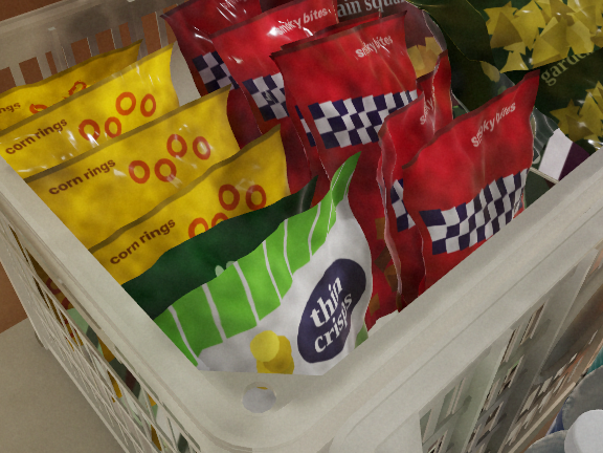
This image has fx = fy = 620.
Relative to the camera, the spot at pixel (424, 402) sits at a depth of 186 mm.
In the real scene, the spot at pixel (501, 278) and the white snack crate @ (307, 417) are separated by 97 mm, point to point.
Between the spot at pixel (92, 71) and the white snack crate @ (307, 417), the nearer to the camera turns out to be the white snack crate @ (307, 417).
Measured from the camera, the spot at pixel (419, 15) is 484 mm away.
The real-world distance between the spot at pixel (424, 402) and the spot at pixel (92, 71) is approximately 319 mm.
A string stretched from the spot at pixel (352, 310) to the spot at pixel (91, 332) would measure 195 mm.
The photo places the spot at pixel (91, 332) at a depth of 407 mm.
